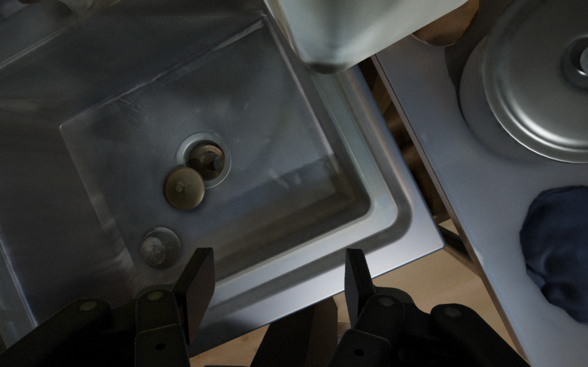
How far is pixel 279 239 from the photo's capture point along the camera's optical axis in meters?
0.618

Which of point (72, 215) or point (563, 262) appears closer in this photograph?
point (563, 262)

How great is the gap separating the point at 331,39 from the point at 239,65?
0.543m

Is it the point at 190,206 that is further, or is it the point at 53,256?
the point at 190,206

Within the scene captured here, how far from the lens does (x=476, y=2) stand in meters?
0.379

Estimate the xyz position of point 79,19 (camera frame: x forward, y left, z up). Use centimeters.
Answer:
(50.1, 29.7, 22.7)

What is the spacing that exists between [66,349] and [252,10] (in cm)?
66.2

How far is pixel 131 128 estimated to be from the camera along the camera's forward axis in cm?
72.4

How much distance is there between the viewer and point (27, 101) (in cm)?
61.7

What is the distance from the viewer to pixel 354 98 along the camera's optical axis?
17.76 inches

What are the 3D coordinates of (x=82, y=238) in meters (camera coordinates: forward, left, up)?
(0.663, 0.387, -0.100)

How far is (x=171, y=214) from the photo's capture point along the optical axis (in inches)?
28.28

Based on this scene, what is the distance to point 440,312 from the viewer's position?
107mm

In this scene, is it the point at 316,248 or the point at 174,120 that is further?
the point at 174,120

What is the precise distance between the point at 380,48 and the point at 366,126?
8.26 inches

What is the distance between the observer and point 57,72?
58.0 cm

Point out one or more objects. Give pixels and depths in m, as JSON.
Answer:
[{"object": "tarnished drain plug", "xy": [187, 196], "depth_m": 0.700}, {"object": "metal pot", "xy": [476, 118], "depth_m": 0.391}]

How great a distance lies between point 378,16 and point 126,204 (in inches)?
26.36
